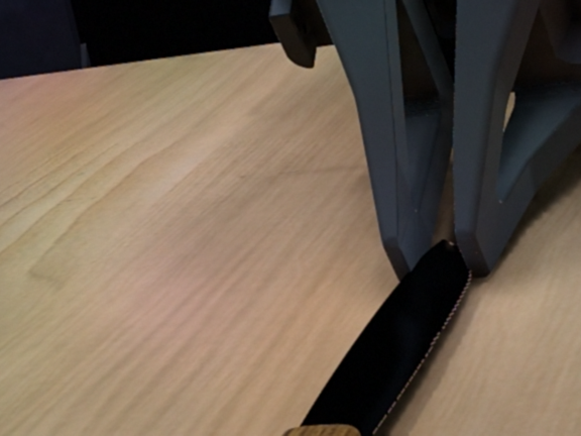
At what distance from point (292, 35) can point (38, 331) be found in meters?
0.10

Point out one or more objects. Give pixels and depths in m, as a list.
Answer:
- knife (408, 313): 0.375 m

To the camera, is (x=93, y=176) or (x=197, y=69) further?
(x=197, y=69)

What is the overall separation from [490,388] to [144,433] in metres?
0.06

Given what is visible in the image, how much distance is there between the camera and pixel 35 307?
0.44m

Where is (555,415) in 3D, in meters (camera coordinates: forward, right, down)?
(0.329, 0.043, 0.032)

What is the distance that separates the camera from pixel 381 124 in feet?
1.32

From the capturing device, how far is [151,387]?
379 mm

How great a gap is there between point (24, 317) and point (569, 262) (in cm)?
11.8

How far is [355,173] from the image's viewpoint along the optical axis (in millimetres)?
492

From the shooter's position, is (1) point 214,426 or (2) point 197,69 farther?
(2) point 197,69

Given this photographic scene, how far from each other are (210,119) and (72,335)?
0.552ft

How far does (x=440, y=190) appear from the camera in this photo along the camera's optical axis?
17.03 inches

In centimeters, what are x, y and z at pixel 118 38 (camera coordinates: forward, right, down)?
(171.5, -14.4, -15.0)

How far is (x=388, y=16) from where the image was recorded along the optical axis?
411mm

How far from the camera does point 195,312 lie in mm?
416

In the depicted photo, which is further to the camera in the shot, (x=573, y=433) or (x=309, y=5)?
(x=309, y=5)

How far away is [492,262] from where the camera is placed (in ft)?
1.31
